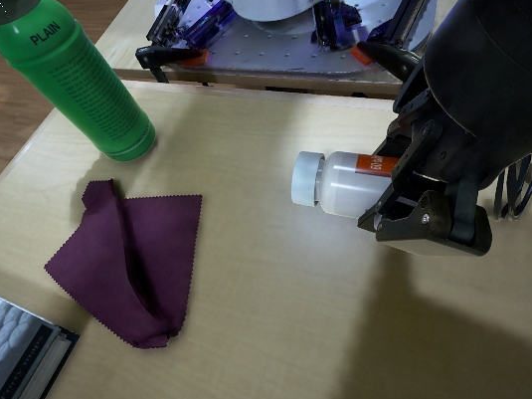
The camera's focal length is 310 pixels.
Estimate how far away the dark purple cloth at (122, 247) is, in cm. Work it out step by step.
Real size ≈ 12.8 cm
Edges: (108, 329), (132, 198)
Apparent size = √((132 − 108)² + (329 − 198)²) = 133 px
Distance from the camera = focal length × real size / apparent size = 310 × 12.8 / 133 = 29.8 cm
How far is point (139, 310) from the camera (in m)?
0.266
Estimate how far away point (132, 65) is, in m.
0.537
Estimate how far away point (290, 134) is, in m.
0.346
